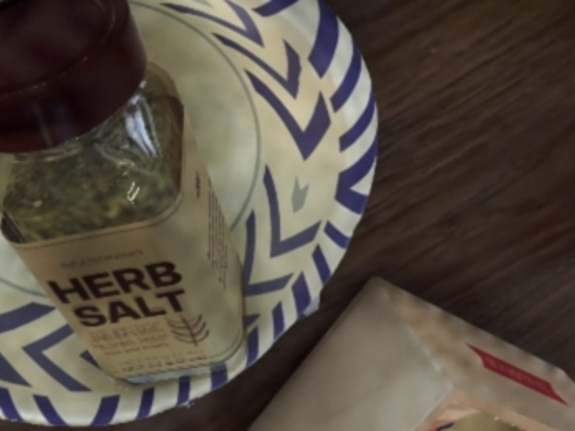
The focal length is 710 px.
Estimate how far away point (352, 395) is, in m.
0.258
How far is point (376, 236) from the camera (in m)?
0.265
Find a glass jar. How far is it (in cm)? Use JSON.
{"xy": [96, 246], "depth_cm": 16.1}
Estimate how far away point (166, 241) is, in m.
0.162
